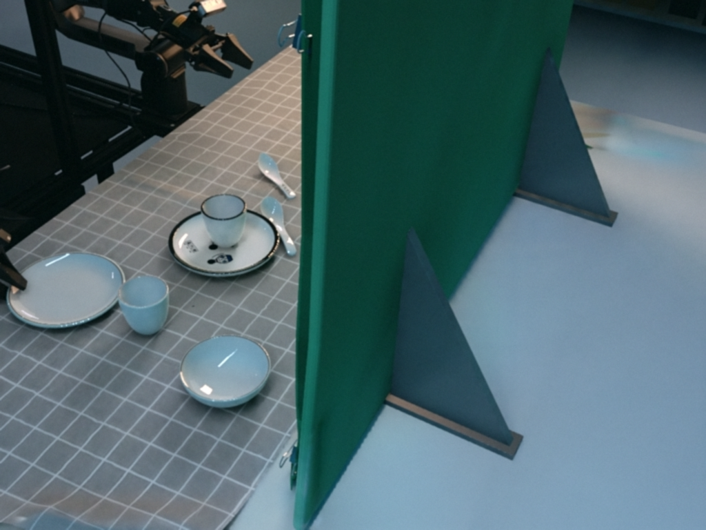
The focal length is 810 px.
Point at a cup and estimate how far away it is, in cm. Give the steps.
Position in the image: (150, 297)
Edges: (143, 275), (143, 333)
Size in the image = 333 − 275 = 58 px
Actual size ≈ 8.8 cm
Distance = focal length × actual size / size in the image = 810 × 8.8 / 58 = 122.9 cm
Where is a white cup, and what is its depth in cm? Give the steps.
Position in the image: (214, 213)
Edges: (223, 194), (223, 246)
Size in the image = 246 − 194 = 52 px
Actual size ≈ 9.1 cm
Distance = focal length × actual size / size in the image = 810 × 9.1 / 52 = 141.8 cm
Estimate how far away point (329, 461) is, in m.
0.981
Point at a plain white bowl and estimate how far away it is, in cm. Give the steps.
Position in the image: (241, 359)
Edges: (179, 370), (270, 370)
Size in the image = 270 − 179 = 91 px
Actual size ≈ 12.6 cm
Distance = focal length × actual size / size in the image = 810 × 12.6 / 91 = 112.2 cm
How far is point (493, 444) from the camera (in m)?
1.094
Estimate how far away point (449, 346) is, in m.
1.044
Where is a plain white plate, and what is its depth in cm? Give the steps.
Position in the image: (54, 283)
Edges: (7, 304), (124, 275)
Size in the image = √((124 − 7)² + (304 − 275)²) = 121 px
Actual size ≈ 18.0 cm
Distance = focal length × actual size / size in the image = 810 × 18.0 / 121 = 120.5 cm
